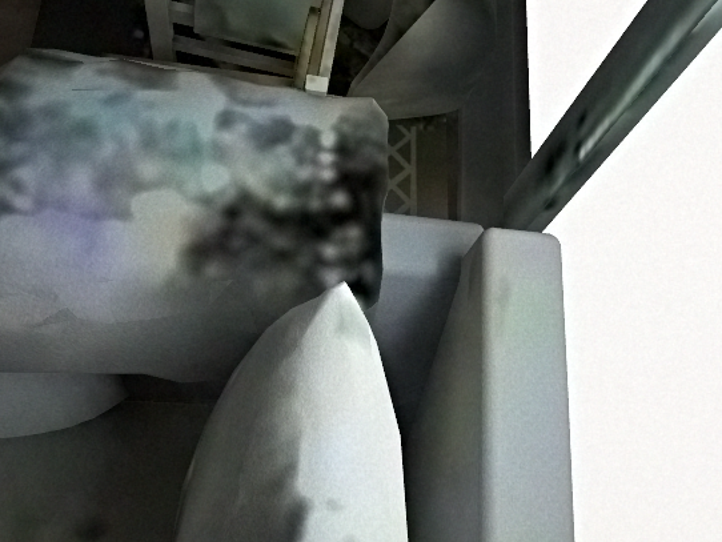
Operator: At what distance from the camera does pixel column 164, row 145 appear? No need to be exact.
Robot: ~1.10m
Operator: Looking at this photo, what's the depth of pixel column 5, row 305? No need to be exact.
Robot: ~1.07m
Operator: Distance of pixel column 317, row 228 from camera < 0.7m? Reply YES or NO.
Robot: NO
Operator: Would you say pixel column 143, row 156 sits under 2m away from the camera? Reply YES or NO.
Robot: YES
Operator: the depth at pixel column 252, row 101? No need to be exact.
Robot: ~1.16m
